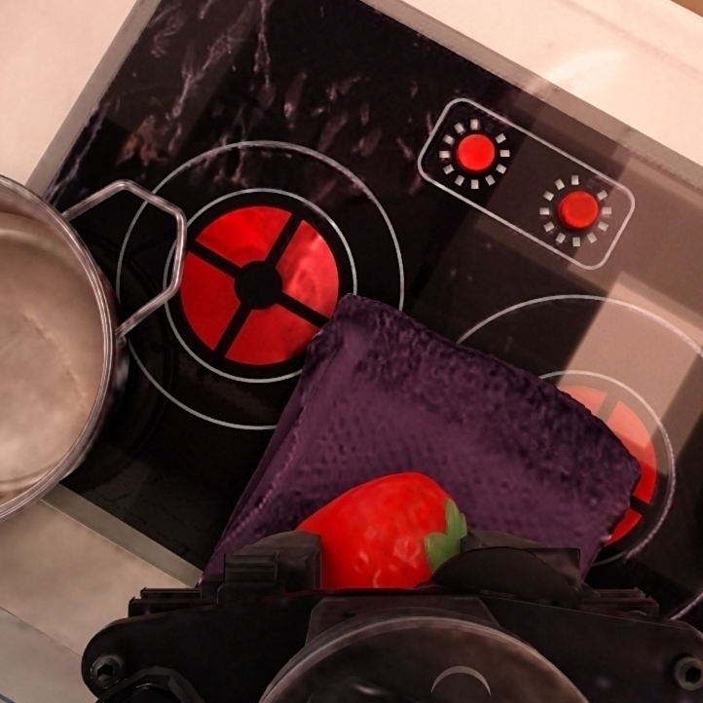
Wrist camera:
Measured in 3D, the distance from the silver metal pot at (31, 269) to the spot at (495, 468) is 0.16 meters.
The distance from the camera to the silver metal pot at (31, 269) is 0.21 meters.
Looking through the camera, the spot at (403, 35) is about 0.21 meters away.
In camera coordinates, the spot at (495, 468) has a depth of 0.19 meters.
